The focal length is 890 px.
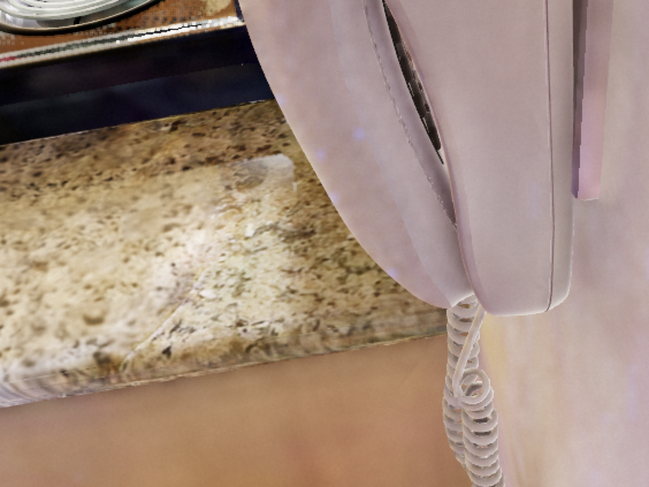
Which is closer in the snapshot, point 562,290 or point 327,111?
point 327,111

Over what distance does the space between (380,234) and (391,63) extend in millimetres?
53

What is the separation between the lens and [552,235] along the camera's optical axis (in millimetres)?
247

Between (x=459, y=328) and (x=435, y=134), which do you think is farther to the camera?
(x=459, y=328)

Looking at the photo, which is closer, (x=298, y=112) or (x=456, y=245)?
(x=298, y=112)

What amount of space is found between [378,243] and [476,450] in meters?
0.147

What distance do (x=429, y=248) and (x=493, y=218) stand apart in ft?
0.073

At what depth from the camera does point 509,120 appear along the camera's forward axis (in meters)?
0.220

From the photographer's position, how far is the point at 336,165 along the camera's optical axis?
236mm

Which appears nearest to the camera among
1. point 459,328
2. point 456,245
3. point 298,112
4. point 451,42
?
point 451,42

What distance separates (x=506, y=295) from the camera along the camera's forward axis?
0.262 m

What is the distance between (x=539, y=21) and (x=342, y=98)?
0.050m

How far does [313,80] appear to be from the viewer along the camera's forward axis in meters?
0.217

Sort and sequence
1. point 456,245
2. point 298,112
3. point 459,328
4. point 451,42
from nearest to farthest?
point 451,42 < point 298,112 < point 456,245 < point 459,328

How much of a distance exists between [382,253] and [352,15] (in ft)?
0.255

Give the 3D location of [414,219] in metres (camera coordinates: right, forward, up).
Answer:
(0.025, 0.247, 0.007)

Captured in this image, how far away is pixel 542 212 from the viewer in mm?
240

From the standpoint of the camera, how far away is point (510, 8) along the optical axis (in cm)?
19.9

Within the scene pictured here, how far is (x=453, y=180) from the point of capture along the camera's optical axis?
234mm

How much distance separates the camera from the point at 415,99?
23.2cm

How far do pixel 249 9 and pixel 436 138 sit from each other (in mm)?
62

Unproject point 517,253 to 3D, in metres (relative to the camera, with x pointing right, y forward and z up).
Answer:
(0.055, 0.250, -0.003)

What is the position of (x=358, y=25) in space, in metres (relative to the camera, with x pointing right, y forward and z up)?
(0.008, 0.207, 0.051)
